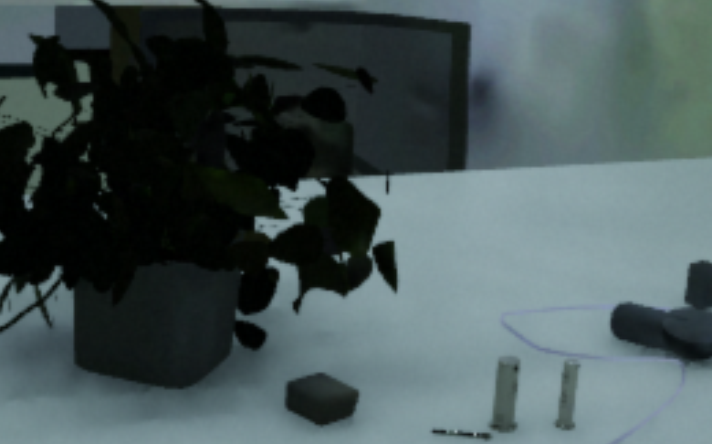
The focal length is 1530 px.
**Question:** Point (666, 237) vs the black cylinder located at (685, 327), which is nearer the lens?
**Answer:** black cylinder located at (685, 327)

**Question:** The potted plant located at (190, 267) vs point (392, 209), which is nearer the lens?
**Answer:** potted plant located at (190, 267)

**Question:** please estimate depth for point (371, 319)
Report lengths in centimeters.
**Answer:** 164

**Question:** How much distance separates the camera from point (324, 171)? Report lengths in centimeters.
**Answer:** 224

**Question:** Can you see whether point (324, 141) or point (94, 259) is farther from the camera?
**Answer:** point (324, 141)

